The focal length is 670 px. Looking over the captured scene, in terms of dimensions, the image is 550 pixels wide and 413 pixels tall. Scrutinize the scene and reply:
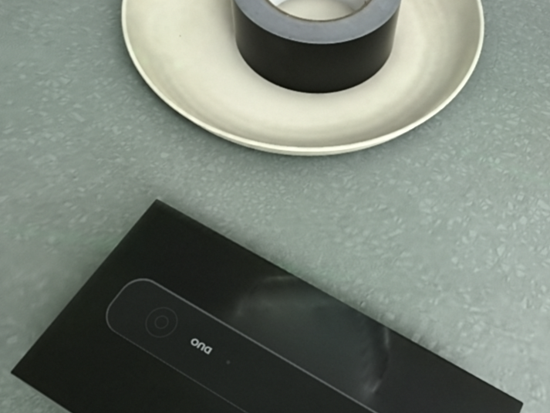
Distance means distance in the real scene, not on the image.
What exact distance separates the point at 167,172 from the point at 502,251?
0.218 metres

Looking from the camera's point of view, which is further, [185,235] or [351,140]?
[351,140]

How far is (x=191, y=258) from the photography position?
325 millimetres

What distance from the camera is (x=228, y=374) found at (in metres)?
0.297

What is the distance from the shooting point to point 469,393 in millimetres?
288

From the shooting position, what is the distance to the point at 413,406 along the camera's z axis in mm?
287

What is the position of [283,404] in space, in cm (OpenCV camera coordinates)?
(0.4, 8.5, 28.9)

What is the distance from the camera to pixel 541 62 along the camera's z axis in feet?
1.572

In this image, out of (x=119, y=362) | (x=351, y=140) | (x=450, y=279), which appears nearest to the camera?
(x=119, y=362)

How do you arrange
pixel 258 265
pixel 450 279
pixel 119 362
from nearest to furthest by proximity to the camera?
1. pixel 119 362
2. pixel 258 265
3. pixel 450 279

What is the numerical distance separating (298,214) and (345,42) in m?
0.113

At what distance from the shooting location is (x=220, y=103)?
45.6cm

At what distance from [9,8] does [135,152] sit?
0.541 ft

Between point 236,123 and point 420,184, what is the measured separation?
0.420 ft

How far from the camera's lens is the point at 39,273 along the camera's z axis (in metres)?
0.407

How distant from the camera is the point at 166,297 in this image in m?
0.315

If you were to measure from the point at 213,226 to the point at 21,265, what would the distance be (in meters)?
0.111

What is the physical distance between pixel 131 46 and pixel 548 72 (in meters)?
0.296

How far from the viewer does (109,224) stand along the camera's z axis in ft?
1.382

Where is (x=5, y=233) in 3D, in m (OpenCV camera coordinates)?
(-0.159, 0.016, 0.420)

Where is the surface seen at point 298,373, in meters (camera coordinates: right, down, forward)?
(0.011, 0.073, 0.296)

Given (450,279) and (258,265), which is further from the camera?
(450,279)
